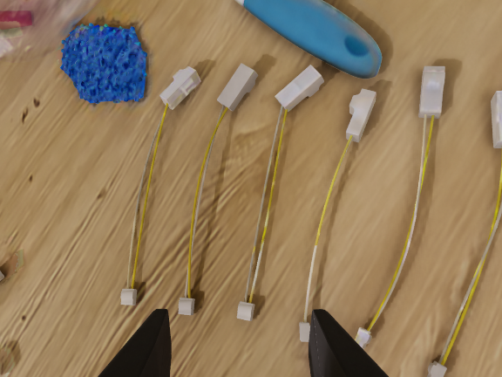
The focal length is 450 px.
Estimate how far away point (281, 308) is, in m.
0.227
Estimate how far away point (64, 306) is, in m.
0.263
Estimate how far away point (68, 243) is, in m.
0.275
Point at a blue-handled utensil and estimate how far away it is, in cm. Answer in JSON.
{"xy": [350, 54], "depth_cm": 24.5}
